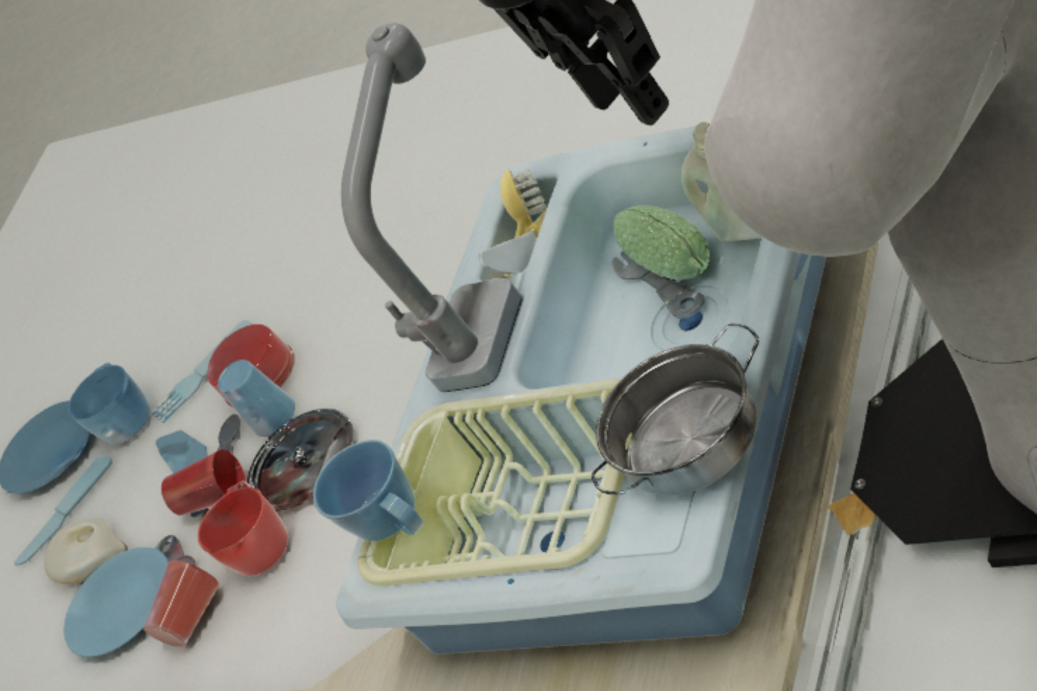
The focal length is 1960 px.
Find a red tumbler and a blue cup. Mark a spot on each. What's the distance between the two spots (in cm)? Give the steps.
Red tumbler: pixel (214, 471), depth ≈ 153.4 cm
Blue cup: pixel (387, 496), depth ≈ 121.6 cm
Difference in the image plane ≈ 18.2 cm
Depth difference = 153.4 - 121.6 = 31.8 cm
Straight-line distance = √(difference in the image plane² + depth difference²) = √(18.2² + 31.8²) = 36.6 cm
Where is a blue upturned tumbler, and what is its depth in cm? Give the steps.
Location: (264, 419)
Opposite edges: (230, 363), (282, 426)
Apparent span = √((282 - 230)² + (426 - 363)²) = 82 px
Physical span ≈ 6.3 cm
Depth = focal length × physical span / apparent span = 1960 × 6.3 / 82 = 150.6 cm
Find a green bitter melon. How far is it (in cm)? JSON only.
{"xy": [673, 253], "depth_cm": 134.4}
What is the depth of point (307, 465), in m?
1.505
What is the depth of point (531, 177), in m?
1.399
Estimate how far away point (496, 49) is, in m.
1.745
